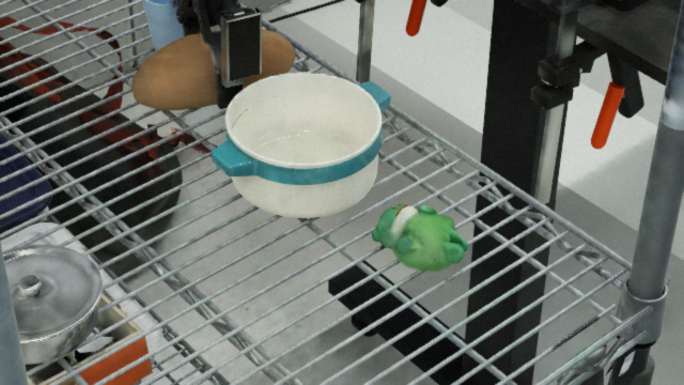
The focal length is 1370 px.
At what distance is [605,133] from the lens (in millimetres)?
1347

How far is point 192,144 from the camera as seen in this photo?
1.15 m

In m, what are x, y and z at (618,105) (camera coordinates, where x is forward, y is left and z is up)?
(1.335, -0.270, 0.085)

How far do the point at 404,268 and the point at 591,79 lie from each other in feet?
2.08

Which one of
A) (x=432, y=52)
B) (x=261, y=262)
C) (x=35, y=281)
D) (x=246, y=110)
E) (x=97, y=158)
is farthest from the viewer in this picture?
(x=432, y=52)

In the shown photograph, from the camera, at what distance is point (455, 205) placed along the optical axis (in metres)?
1.09

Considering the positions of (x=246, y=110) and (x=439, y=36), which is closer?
(x=246, y=110)

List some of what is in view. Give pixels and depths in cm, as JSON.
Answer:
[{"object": "small steel saucepan", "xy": [31, 353], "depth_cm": 93.9}, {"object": "small green toy", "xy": [402, 232], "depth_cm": 102.3}, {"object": "white pot", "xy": [320, 118], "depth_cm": 115.0}]

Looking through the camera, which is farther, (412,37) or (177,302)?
(412,37)

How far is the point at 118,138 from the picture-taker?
78.80 inches

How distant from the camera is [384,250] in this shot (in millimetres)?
2141

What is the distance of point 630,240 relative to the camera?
2166 millimetres

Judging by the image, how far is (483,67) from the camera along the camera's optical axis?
2540 mm

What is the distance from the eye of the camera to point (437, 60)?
100.71 inches

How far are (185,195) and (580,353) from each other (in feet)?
4.45

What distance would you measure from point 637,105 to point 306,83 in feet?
1.30

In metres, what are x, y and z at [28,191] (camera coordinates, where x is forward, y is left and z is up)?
(1.713, 0.394, 0.001)

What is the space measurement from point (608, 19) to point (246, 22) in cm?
35.9
